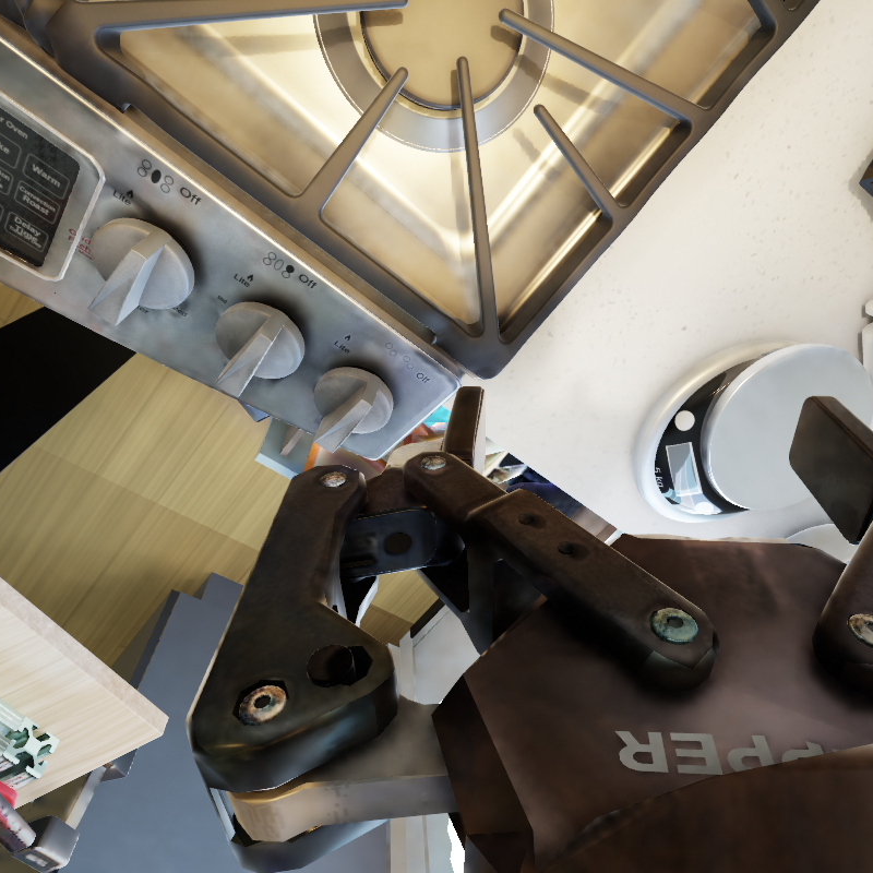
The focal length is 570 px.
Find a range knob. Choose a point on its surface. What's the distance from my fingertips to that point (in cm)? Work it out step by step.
Where the fingertips would meet: pixel (633, 403), depth ≈ 16.9 cm
Range knob: pixel (271, 341), depth ≈ 32.7 cm
Forward = object depth − fingertip depth = 32.7 − 16.9 = 15.8 cm
Right of the fingertips ≈ -17.3 cm
Down from the fingertips ≈ -4.5 cm
Distance = √(forward² + right² + down²) = √(15.8² + (-17.3)² + (-4.5)²) = 23.9 cm
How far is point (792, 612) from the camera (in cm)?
8.2
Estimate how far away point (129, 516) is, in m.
1.381
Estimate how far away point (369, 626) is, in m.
1.691
